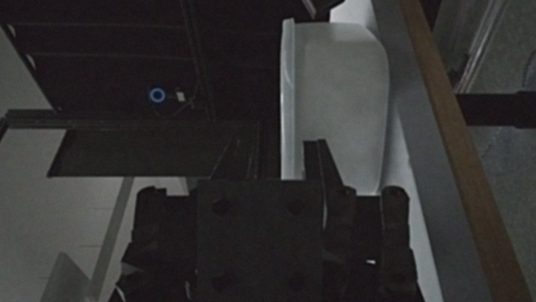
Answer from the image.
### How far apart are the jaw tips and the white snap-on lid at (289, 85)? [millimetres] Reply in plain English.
Approximately 42 millimetres.

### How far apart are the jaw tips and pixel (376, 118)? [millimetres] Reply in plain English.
Approximately 64 millimetres.

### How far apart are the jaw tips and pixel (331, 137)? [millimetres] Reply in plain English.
Approximately 40 millimetres.

